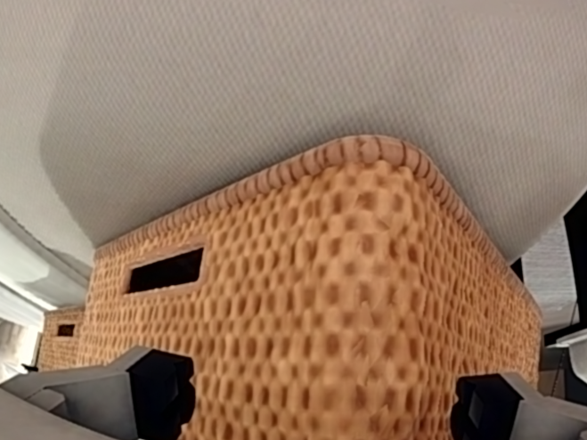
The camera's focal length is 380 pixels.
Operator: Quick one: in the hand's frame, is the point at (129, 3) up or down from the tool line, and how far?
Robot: Up: 130 mm.
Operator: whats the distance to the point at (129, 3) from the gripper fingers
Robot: 163 mm.
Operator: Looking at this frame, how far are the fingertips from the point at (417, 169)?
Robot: 87 mm.
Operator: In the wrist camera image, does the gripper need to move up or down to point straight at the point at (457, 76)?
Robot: Up.
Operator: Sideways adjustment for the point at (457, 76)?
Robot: Right: 54 mm.
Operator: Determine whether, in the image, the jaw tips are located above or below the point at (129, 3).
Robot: Below.
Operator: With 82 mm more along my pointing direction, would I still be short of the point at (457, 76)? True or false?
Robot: False.
